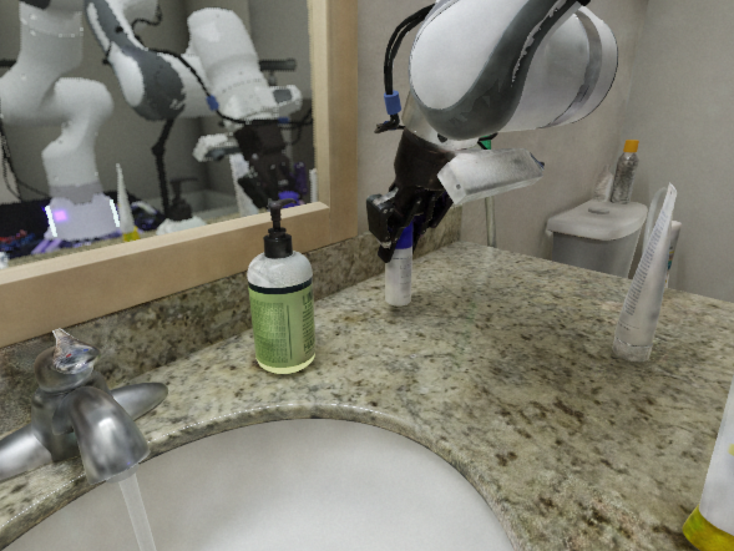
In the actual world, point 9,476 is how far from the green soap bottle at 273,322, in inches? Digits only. 9.5
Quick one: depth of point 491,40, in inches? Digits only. 10.9
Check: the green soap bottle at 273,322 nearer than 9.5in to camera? no
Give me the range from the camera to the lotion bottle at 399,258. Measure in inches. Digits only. 22.7
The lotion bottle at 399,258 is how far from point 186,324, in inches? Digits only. 10.7
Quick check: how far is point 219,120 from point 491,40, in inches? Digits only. 12.5
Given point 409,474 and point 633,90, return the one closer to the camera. point 409,474
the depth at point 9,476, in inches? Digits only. 13.7
